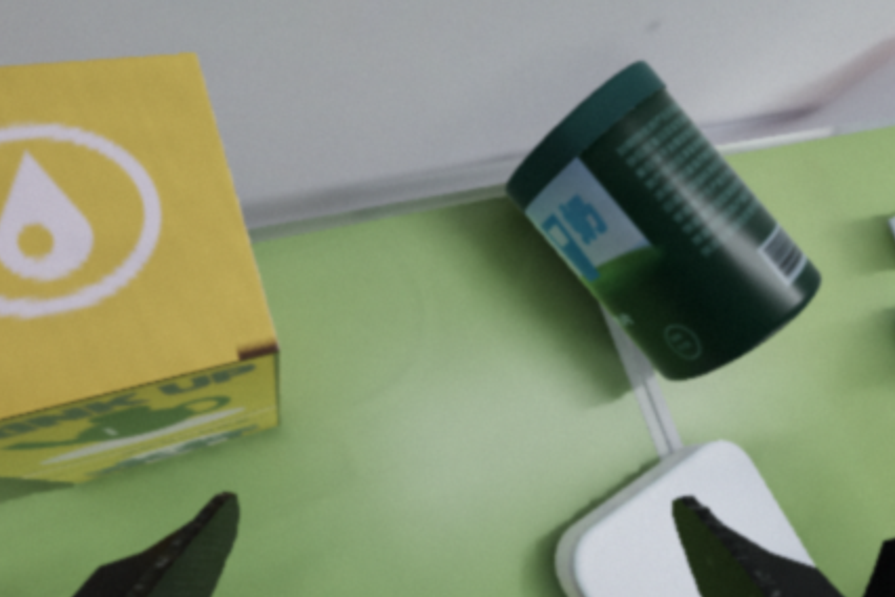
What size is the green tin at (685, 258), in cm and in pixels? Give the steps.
Physical size ≈ 13.4 cm
Opposite edges: (590, 145), (758, 344)
Size in pixels = √((758 - 590)² + (344 - 145)²) = 260 px
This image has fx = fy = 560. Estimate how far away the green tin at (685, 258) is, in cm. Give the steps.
Depth = focal length · physical size / size in pixels = 560 · 13.4 / 260 = 28.9 cm
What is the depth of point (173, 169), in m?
0.156
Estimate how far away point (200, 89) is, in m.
0.164
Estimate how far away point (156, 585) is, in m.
0.093
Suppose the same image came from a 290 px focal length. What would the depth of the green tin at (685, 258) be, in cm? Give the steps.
Depth = focal length · physical size / size in pixels = 290 · 13.4 / 260 = 14.9 cm
